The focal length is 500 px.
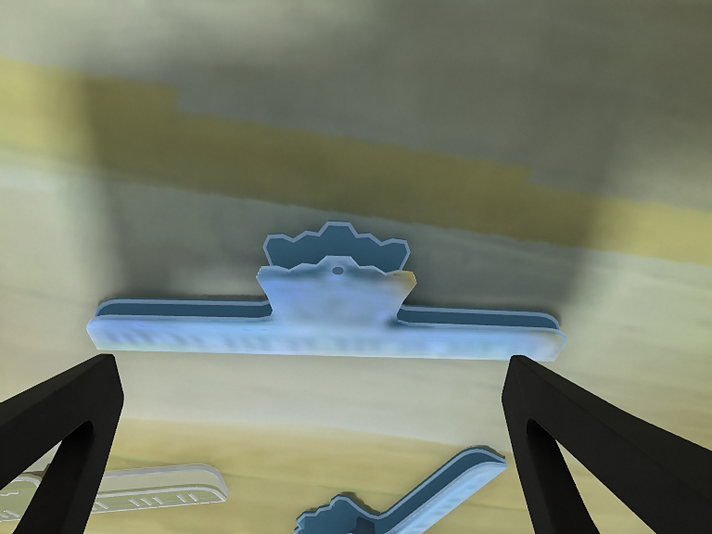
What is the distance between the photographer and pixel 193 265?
0.479 ft

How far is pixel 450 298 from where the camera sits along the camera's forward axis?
0.508 feet

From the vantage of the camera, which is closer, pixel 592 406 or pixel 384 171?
pixel 592 406

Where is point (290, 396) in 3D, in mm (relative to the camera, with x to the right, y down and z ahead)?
(-23, 45, 173)

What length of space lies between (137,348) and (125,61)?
0.272ft

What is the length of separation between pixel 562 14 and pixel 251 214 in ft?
0.301

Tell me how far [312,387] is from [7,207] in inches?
4.11

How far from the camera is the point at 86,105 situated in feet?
0.403

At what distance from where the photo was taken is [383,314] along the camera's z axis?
142 millimetres

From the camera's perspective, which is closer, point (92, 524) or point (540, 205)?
point (540, 205)

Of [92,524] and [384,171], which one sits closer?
[384,171]

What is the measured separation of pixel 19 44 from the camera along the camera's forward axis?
116 millimetres

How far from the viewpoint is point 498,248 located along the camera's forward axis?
14.7 cm

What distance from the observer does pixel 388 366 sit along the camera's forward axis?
0.168m

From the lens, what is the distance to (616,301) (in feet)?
0.517

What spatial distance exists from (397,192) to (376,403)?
3.11 inches

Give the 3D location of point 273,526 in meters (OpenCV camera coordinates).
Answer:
(-0.034, 0.108, 0.208)
